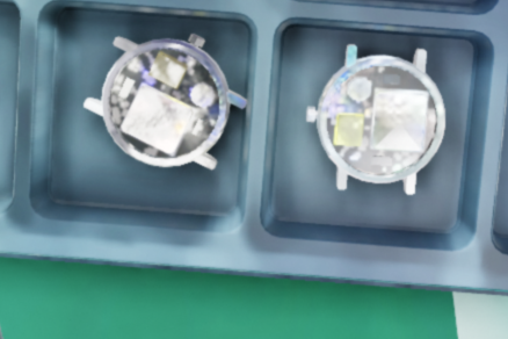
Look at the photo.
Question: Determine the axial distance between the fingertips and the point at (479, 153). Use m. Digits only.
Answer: 0.108

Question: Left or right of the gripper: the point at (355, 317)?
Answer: right

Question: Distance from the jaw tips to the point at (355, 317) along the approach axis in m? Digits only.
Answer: 0.092

